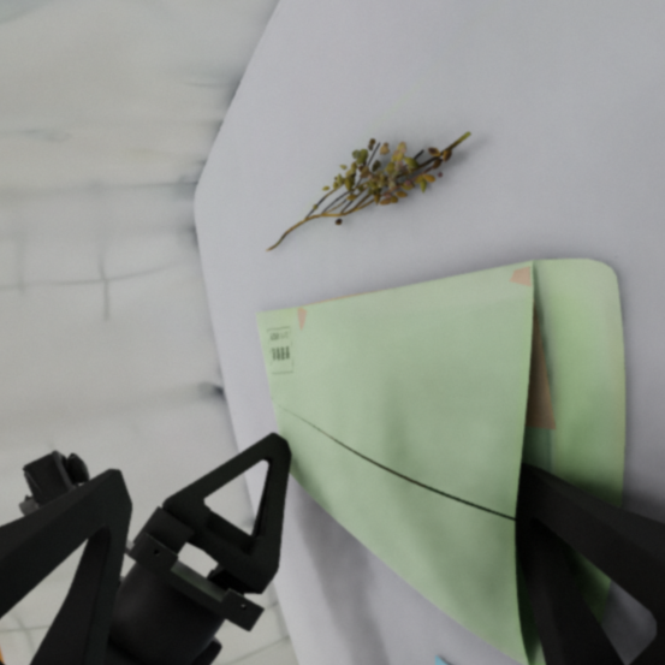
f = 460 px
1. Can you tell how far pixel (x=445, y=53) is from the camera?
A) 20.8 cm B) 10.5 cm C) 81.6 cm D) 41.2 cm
B)
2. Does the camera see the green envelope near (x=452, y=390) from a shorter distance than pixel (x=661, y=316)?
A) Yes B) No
B)
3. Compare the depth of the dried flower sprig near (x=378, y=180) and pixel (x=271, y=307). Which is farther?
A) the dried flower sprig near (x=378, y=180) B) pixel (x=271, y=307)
B)
